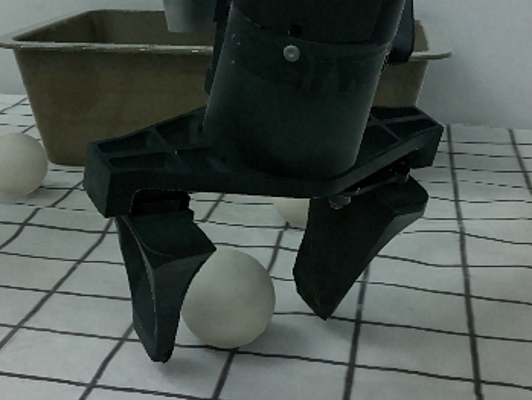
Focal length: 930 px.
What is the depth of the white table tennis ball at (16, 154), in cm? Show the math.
Actual size ≈ 3.9 cm
Opposite edges: (16, 132), (16, 195)
Size in the image = 195 - 132 = 63 px
Depth = focal length · actual size / size in the image = 930 · 3.9 / 63 = 57.6 cm
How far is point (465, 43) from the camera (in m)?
0.768
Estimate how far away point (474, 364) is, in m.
0.375
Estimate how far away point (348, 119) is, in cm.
31.0
